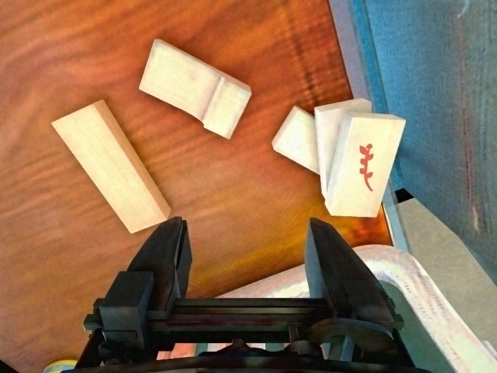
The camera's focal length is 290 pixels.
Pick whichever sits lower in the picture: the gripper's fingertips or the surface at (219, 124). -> the gripper's fingertips
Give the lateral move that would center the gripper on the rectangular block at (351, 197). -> right 6.1 centimetres
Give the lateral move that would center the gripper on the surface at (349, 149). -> right 5.5 centimetres
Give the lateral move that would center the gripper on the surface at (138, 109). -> left 7.2 centimetres
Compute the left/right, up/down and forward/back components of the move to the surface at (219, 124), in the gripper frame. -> left 1.7 centimetres; up 3.9 centimetres; forward 5.7 centimetres
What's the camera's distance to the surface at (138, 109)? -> 18.8 centimetres
